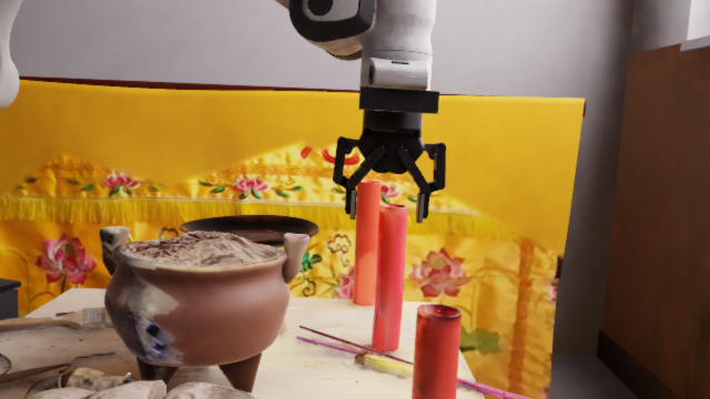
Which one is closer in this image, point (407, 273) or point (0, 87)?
point (0, 87)

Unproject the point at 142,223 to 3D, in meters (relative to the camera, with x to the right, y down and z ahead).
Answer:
(-0.433, 0.049, 1.265)

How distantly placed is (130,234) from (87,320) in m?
0.46

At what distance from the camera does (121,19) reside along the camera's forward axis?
6.540ft

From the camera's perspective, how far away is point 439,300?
4.317ft

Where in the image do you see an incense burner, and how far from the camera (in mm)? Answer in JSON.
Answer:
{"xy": [226, 318], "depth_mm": 584}

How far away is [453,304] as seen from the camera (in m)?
1.32

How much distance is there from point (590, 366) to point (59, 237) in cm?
167.3

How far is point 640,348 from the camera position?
185.9cm

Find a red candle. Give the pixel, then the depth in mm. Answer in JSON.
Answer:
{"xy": [387, 243], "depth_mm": 784}

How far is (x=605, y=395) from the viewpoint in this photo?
1.85 meters

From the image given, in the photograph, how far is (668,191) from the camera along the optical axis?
1.74 meters

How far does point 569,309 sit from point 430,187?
1542 millimetres

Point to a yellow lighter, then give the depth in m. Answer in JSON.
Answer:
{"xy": [378, 360], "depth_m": 0.741}

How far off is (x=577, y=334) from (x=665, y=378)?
44.4cm

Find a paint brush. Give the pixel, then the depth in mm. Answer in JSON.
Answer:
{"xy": [77, 318], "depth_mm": 835}

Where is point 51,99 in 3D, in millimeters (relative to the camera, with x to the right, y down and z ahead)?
(-598, -198, 1223)

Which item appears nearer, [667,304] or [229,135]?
[229,135]

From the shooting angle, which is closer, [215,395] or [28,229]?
[215,395]

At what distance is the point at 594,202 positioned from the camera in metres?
2.08

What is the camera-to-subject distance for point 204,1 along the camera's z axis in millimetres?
1987
